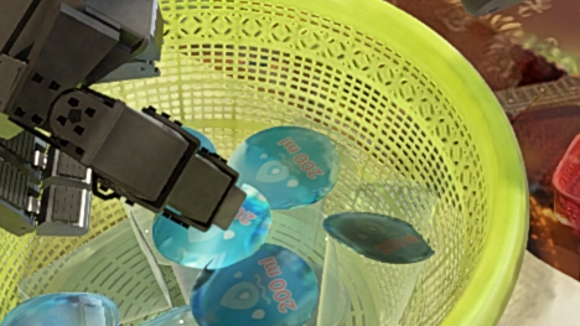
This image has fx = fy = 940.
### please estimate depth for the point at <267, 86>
roughly 25.8 in

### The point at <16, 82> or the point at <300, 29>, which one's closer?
the point at <16, 82>

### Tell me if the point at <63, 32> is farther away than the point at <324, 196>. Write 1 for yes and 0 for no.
0

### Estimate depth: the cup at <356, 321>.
roughly 22.3 in

